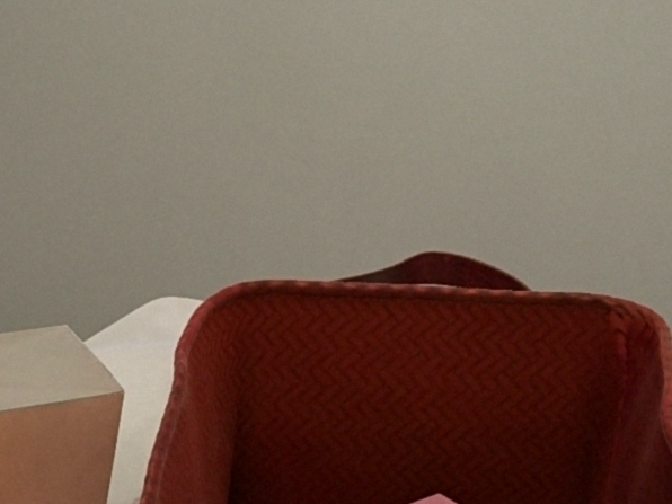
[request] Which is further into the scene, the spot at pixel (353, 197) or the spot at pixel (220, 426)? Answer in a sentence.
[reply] The spot at pixel (353, 197) is further.
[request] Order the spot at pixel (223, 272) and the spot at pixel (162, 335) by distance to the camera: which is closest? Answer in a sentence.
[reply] The nearer one is the spot at pixel (162, 335).
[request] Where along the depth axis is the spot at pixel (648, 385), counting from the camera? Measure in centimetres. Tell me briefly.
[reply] Around 87 cm.
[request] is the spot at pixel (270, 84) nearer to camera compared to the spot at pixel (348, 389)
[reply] No.
